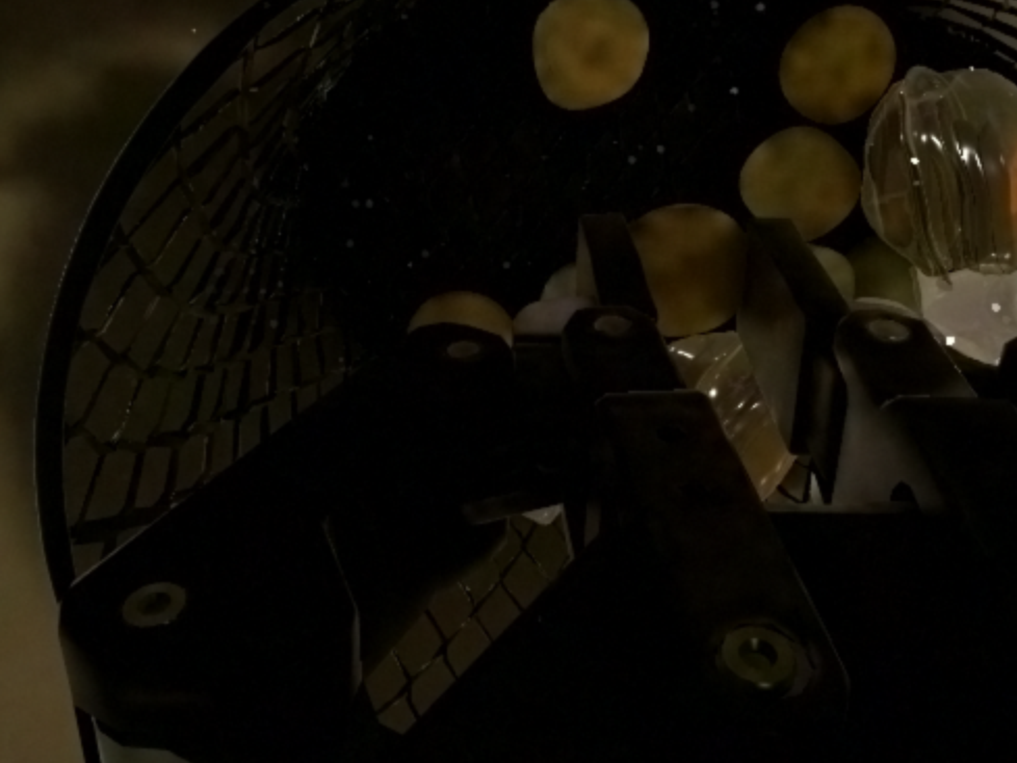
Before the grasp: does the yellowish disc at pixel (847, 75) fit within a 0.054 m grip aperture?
Yep.

